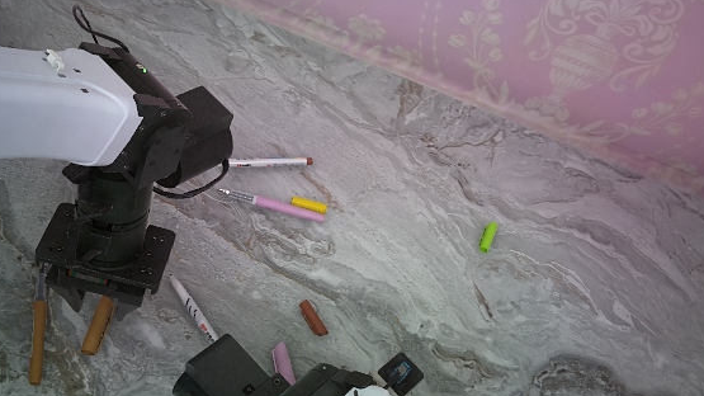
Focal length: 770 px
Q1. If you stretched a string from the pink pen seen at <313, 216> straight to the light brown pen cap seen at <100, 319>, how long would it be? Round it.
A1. 26cm.

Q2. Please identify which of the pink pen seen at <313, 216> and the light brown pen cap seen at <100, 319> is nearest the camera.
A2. The light brown pen cap.

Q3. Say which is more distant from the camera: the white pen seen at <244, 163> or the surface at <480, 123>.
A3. The surface at <480, 123>.

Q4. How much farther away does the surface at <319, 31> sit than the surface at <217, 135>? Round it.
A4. 42cm.

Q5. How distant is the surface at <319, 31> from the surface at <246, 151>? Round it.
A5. 24cm.

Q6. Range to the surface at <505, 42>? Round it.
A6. 101cm.

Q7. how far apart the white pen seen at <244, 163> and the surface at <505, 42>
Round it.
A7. 38cm.

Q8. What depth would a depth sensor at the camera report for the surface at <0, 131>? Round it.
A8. 42cm.

